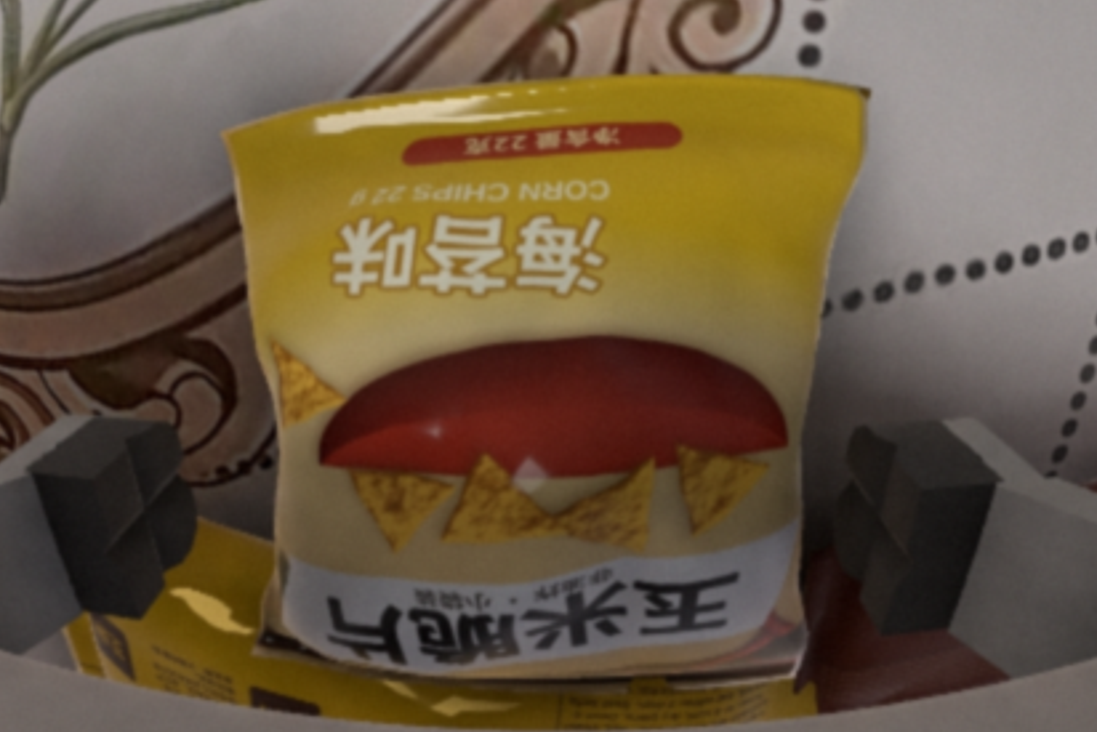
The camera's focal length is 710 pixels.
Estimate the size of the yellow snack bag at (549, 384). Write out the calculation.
Real size ≈ 5.9 cm
Edges: (268, 384), (811, 384)
Size in the image = 811 − 268 = 543 px
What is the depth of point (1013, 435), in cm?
9.7
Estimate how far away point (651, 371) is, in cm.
6.8
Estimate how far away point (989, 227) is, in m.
0.088
